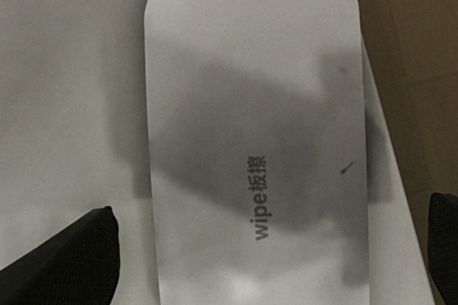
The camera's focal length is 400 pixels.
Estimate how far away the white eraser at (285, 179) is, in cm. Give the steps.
Physical size ≈ 5.9 cm
Opposite edges: (151, 186), (366, 176)
Apparent size = √((366 − 151)² + (186 − 176)²) = 215 px
Depth = focal length × physical size / apparent size = 400 × 5.9 / 215 = 11.0 cm
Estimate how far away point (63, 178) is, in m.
0.141
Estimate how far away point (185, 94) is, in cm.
10.9
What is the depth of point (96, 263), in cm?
10.5
